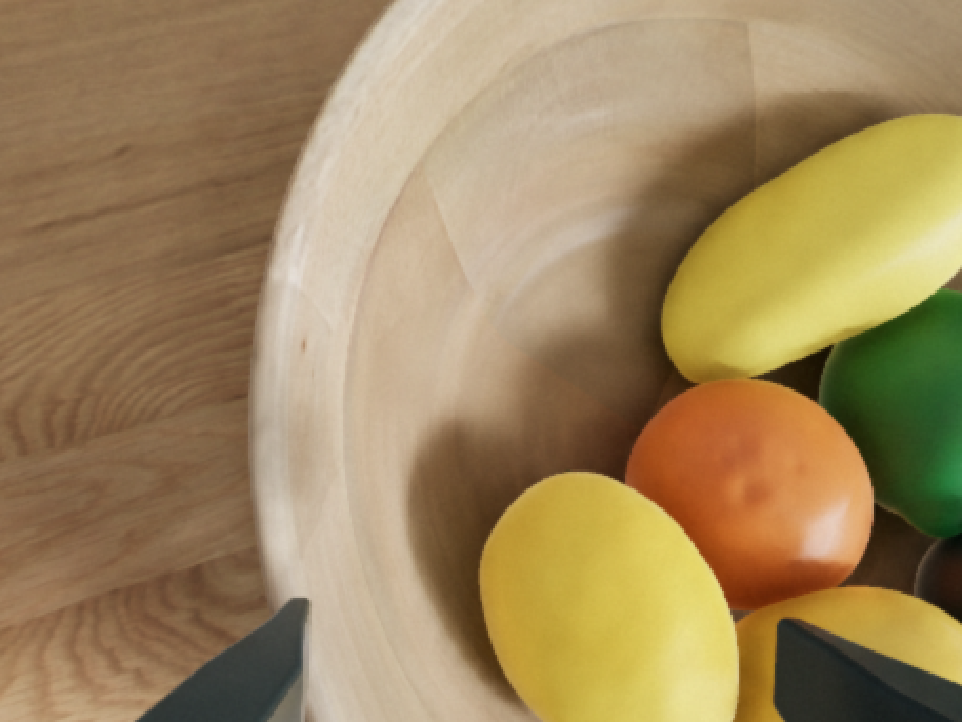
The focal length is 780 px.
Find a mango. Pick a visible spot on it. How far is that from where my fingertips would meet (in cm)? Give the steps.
Where the fingertips would meet: at (542, 663), depth ≈ 14.2 cm
Mango: at (859, 198), depth ≈ 24.6 cm
Forward = object depth - fingertip depth = 24.6 - 14.2 = 10.4 cm
Right of the fingertips ≈ 12.2 cm
Down from the fingertips ≈ -10.7 cm
Straight-line distance = √(forward² + right² + down²) = √(10.4² + 12.2² + (-10.7)²) = 19.3 cm
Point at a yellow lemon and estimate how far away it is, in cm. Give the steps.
Location: (622, 630)
Edges: (505, 672), (711, 569)
Size in pixels = √((711 - 505)² + (672 - 569)²) = 230 px
Real size ≈ 6.4 cm
Depth = focal length × real size / size in pixels = 780 × 6.4 / 230 = 21.7 cm
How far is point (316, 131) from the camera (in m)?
0.172
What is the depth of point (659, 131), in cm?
27.4
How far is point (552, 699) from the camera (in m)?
0.207
